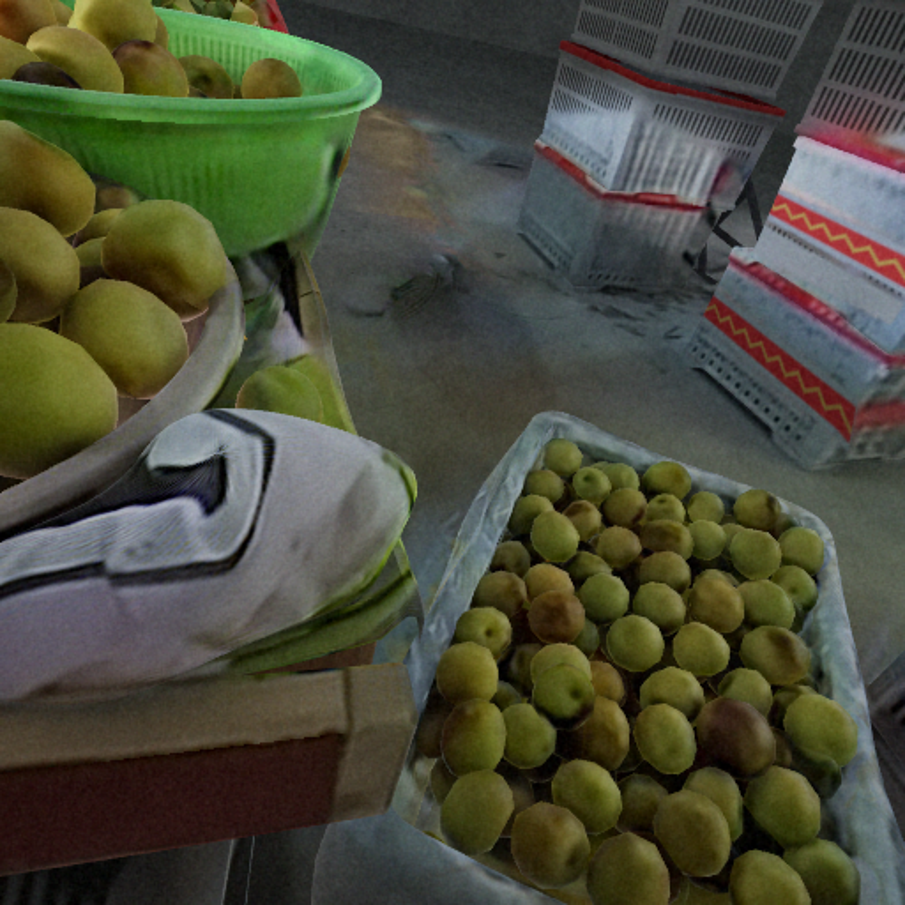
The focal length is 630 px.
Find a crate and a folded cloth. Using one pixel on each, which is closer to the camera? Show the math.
Crate: pixel (752, 311), depth ≈ 120.6 cm
Folded cloth: pixel (239, 573), depth ≈ 12.5 cm
Compare the depths: 12.5 < 120.6
Closer: folded cloth
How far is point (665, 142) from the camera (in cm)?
138.5
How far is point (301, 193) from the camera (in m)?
0.343
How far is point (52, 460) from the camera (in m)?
0.151
